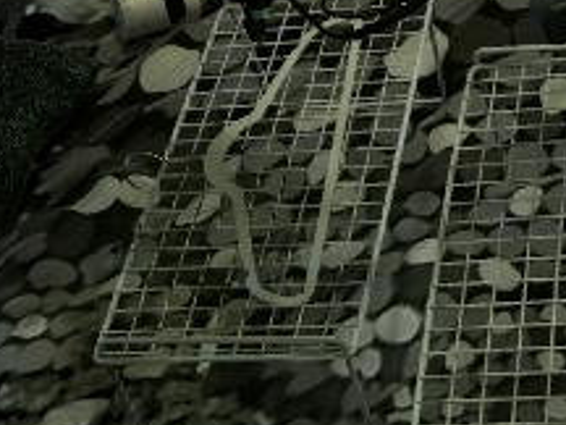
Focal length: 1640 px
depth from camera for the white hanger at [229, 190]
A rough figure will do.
Somewhere near 1.6 m.
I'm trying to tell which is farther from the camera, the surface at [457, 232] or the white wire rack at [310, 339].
The surface at [457, 232], I'd say.
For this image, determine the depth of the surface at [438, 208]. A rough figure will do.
1.8 m.
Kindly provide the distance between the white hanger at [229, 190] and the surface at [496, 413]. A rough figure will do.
That's roughly 0.3 m.
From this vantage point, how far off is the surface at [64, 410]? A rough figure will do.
The camera is 1.7 m from the surface at [64, 410].
